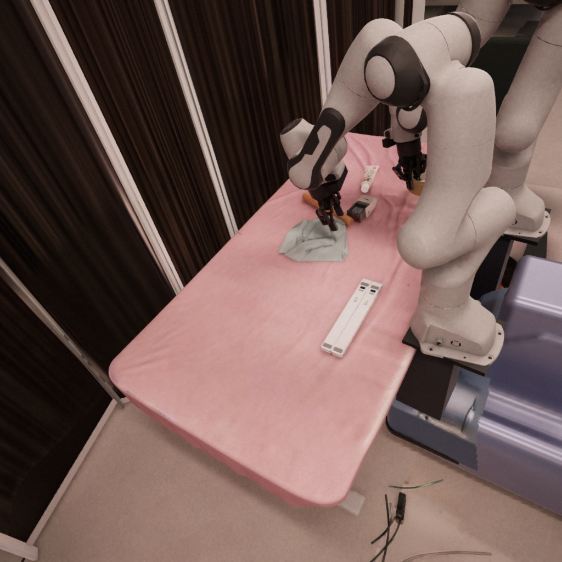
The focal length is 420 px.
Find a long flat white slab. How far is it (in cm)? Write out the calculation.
Location: (365, 291)
Edges: (342, 311), (362, 322)
Size in pixels = sqrt((362 - 342)**2 + (322 - 311)**2) = 23 px
Actual size ~ 6.4 cm
Depth = focal length * actual size / size in pixels = 420 * 6.4 / 23 = 116.9 cm
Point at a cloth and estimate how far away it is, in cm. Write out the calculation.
Location: (310, 234)
Edges: (284, 239), (346, 239)
Size in pixels = 346 - 284 = 62 px
Actual size ~ 20.8 cm
Depth = focal length * actual size / size in pixels = 420 * 20.8 / 62 = 140.9 cm
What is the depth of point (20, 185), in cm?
117.3
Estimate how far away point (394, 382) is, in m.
1.01
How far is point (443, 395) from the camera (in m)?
1.17
